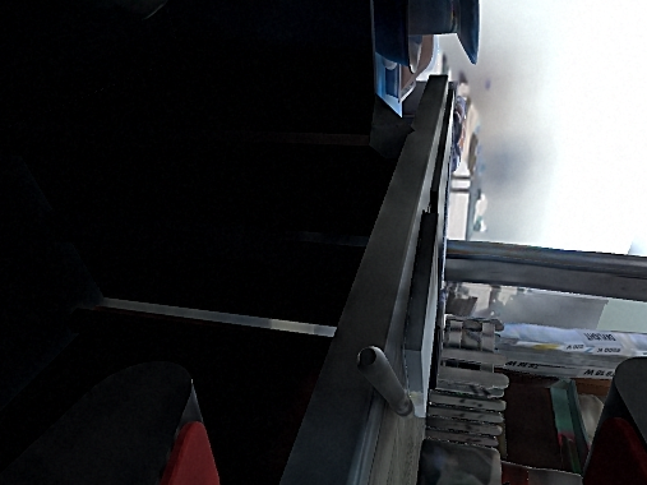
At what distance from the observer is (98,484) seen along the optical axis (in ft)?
0.283

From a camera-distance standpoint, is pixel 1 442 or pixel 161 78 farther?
pixel 1 442

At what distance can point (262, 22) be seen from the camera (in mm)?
581

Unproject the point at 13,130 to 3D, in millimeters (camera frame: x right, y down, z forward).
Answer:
(-479, -178, 716)

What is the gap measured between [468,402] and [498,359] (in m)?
0.072

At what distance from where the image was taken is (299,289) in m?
0.887

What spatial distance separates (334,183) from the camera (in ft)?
2.301

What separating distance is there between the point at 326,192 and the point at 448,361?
1.120ft

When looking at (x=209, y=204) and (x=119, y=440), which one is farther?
(x=209, y=204)

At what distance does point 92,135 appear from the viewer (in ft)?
2.175

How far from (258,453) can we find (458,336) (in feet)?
1.362

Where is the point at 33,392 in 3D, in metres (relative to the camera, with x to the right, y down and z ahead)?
(-0.580, 0.303, 0.943)

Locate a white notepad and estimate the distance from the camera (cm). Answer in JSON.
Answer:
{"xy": [417, 296], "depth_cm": 24.6}

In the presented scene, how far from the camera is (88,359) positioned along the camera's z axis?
39.15 inches

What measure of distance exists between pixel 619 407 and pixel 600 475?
0.018 meters

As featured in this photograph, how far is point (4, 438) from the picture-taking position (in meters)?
0.865

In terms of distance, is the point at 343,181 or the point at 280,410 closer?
the point at 343,181

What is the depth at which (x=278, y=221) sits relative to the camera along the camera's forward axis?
2.597 feet
